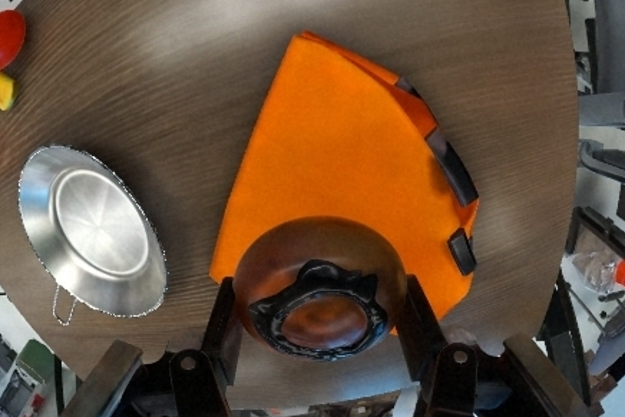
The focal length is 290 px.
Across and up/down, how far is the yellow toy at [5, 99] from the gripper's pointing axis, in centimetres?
To line the gripper up with the yellow toy at [5, 99] in its own frame, it should move 22.4 cm to the left and 9.5 cm up.
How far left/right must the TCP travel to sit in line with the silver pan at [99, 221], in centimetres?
Something like 15.2 cm to the left.
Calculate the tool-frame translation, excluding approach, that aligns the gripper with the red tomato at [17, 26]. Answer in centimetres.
Move 19.5 cm to the left and 14.1 cm up.
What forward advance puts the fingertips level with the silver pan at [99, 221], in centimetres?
The silver pan at [99, 221]: 5.8 cm.
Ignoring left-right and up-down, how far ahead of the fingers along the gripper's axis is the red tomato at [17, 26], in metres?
0.044 m.
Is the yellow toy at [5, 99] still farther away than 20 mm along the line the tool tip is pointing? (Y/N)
Y.
